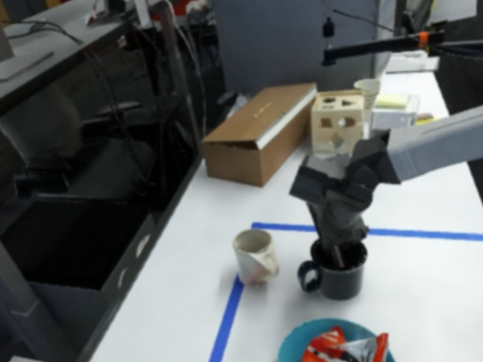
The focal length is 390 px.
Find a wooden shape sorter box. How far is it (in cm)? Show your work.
Pixel: (321, 136)
Edge pixels: (312, 122), (364, 122)
Size in the image = 364 - 312 = 52 px
Physical size: about 14.4 cm
Distance = focal length * physical size / size in the image = 390 * 14.4 / 52 = 108.0 cm
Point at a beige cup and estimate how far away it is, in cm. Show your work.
Pixel: (257, 267)
Edge pixels: (251, 229), (261, 285)
Size in the image = sqrt((261 - 251)^2 + (285 - 229)^2) = 57 px
Physical size: about 12.1 cm
Distance = focal length * physical size / size in the image = 390 * 12.1 / 57 = 82.8 cm
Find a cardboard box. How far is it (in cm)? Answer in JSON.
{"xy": [250, 145], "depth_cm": 134.6}
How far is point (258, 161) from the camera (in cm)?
109.2
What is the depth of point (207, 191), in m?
1.184
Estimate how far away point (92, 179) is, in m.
1.742
